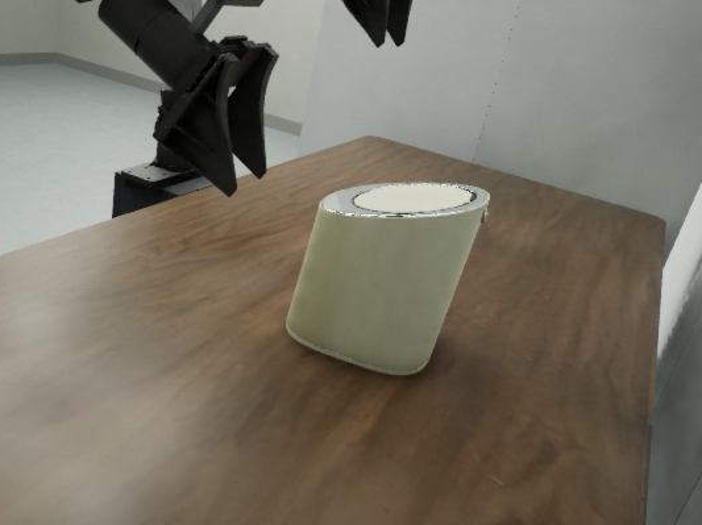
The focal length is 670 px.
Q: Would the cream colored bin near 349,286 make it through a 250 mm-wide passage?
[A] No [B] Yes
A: [B] Yes
